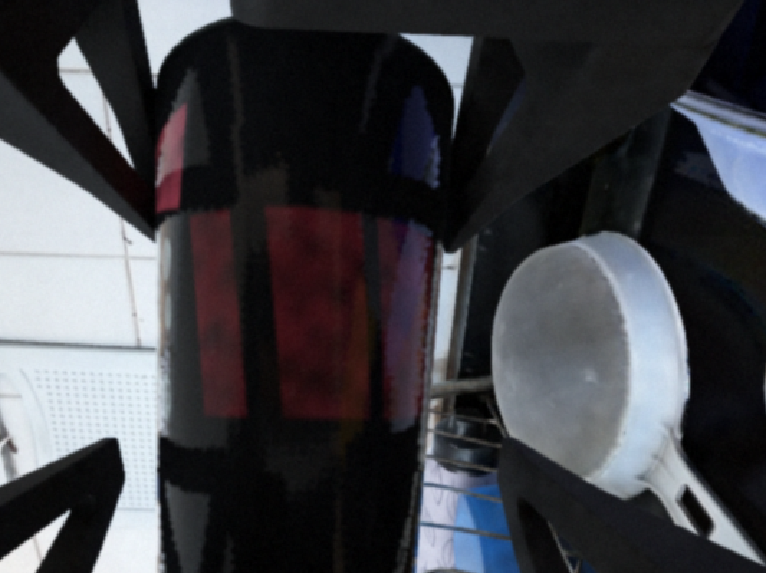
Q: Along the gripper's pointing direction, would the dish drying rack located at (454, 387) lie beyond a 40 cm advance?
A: No.
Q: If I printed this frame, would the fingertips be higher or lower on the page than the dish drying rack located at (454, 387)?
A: Lower.
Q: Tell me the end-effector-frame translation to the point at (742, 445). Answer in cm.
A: Right: 21.2 cm, down: 7.7 cm, forward: 10.0 cm.
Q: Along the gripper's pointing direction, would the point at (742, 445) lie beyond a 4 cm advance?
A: Yes.
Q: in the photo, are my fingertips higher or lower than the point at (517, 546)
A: Higher.
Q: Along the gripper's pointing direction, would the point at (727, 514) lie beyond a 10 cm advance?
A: No.
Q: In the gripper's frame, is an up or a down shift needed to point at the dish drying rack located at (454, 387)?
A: Down.
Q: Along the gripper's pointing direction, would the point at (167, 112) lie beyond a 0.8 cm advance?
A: Yes.
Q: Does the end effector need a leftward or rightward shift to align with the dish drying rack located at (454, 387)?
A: Right.
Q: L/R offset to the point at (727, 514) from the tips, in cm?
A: Right: 18.2 cm.
